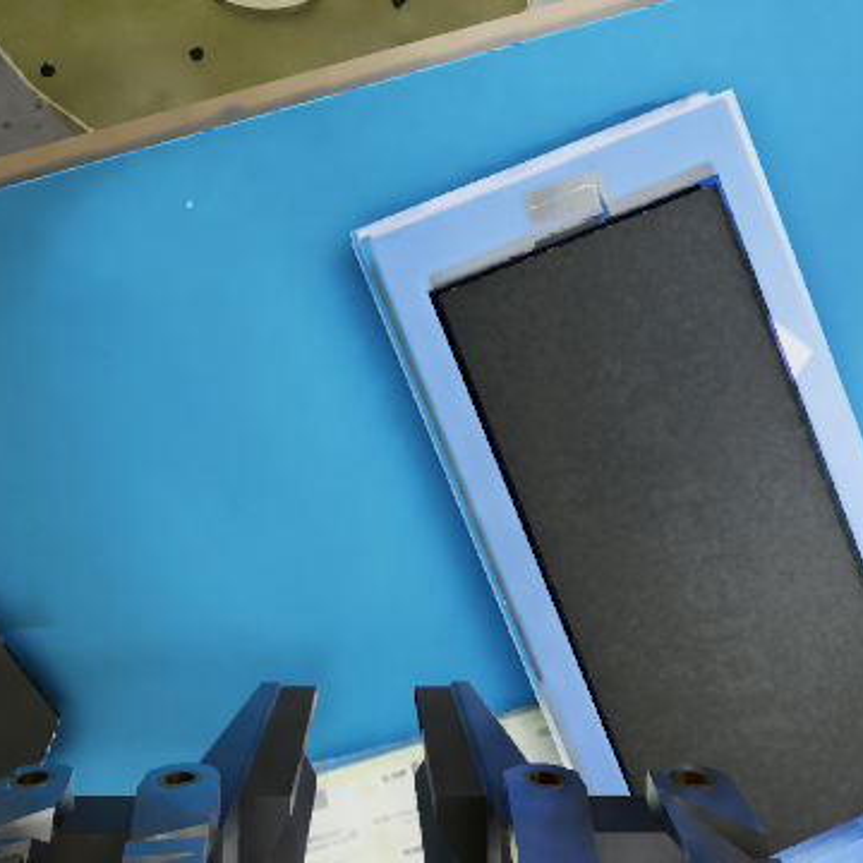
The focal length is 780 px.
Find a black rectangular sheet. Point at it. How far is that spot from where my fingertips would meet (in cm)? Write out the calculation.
Where the fingertips would meet: at (365, 740), depth: about 16.4 cm
Black rectangular sheet: at (677, 382), depth: about 20.3 cm
Ahead = object depth - fingertip depth = 20.3 - 16.4 = 3.9 cm
Right of the fingertips: about 8.1 cm
Down from the fingertips: about -7.7 cm
Distance = sqrt(ahead^2 + right^2 + down^2) = sqrt(3.9^2 + 8.1^2 + (-7.7)^2) = 11.8 cm
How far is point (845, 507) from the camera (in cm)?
20.5
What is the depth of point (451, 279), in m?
0.196
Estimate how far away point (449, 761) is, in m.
0.125
